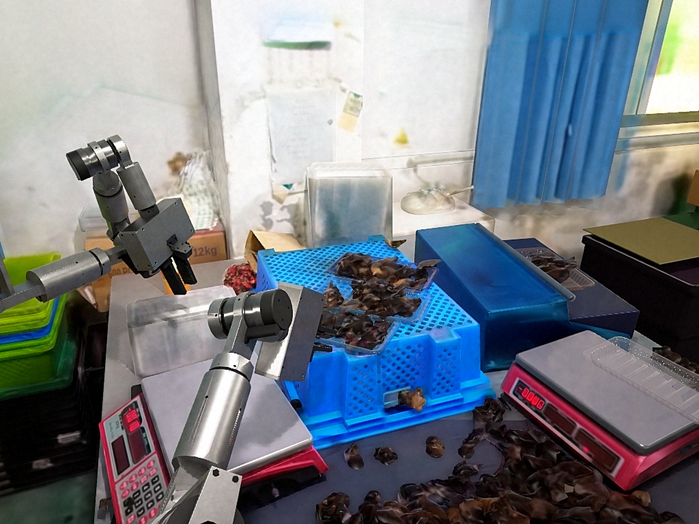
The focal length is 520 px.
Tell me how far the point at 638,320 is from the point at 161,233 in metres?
2.04

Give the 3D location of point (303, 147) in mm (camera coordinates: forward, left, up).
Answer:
(1668, 149, 369)

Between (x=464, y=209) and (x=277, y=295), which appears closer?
(x=277, y=295)

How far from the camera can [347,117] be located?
1.68 m

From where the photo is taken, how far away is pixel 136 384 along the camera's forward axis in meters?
1.13

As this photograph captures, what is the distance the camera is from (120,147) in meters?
0.91

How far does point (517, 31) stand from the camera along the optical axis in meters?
2.11

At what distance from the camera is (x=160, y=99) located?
183.5cm

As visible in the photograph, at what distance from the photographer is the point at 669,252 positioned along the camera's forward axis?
7.415ft

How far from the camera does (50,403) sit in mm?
1717

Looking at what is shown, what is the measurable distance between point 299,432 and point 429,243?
2.438 feet

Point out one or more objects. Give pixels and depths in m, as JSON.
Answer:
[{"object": "tray", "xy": [627, 355], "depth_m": 1.062}, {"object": "upturned blue crate", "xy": [323, 390], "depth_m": 0.983}, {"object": "red scale", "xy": [622, 441], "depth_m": 0.872}]

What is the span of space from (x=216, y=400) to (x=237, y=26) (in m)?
1.25

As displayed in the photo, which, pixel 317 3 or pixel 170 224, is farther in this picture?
pixel 317 3

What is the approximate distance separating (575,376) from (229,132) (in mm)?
1160

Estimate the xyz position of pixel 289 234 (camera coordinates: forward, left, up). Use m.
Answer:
(1.597, 0.185, 0.086)

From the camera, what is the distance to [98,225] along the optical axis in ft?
5.79

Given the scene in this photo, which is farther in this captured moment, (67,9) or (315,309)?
(67,9)
